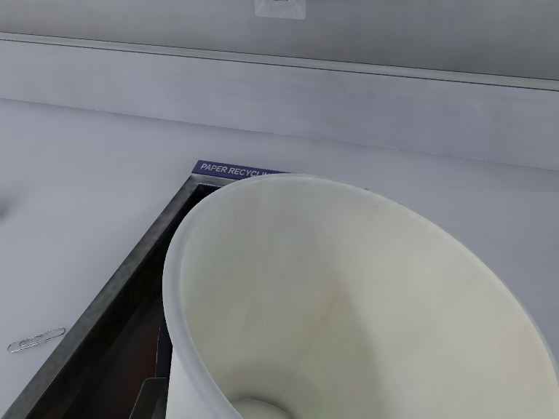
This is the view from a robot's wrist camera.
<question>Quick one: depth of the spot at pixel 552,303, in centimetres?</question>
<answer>40.8 centimetres</answer>
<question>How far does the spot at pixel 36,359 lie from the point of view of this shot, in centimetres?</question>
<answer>38.5 centimetres</answer>
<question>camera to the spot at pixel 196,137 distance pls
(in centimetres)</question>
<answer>64.2 centimetres</answer>
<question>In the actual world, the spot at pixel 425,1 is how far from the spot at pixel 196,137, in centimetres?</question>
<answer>33.2 centimetres</answer>
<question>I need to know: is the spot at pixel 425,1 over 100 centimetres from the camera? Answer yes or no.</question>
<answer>no</answer>
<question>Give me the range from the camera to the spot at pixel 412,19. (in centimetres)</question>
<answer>51.9 centimetres</answer>
